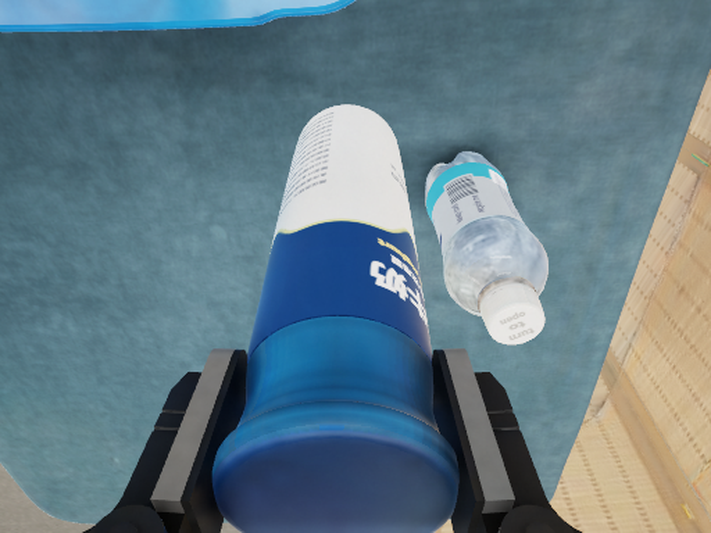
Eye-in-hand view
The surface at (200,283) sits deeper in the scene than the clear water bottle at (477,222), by 16.0 cm.
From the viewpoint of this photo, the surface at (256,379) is 10.5 cm away.
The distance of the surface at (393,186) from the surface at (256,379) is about 8.7 cm.
